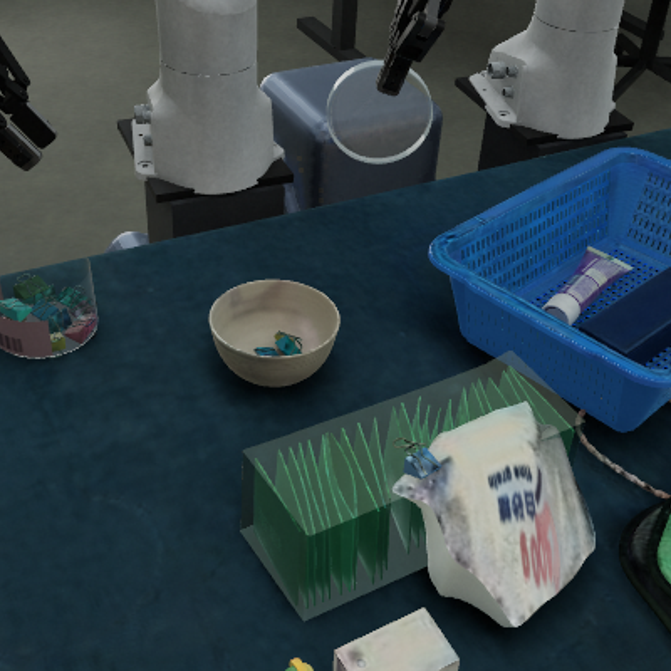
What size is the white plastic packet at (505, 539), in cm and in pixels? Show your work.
Actual size ≈ 13.9 cm
Edge pixels: (462, 426), (534, 612)
Apparent size = √((534 - 462)² + (612 - 426)²) = 199 px
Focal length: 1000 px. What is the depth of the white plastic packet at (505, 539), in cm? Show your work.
Distance from the camera = focal length × actual size / apparent size = 1000 × 13.9 / 199 = 69.8 cm
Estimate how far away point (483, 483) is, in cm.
70.4
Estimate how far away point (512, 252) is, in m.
1.01
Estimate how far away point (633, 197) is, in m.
1.11
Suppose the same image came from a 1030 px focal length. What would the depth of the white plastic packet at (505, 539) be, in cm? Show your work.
Distance from the camera = focal length × actual size / apparent size = 1030 × 13.9 / 199 = 71.9 cm
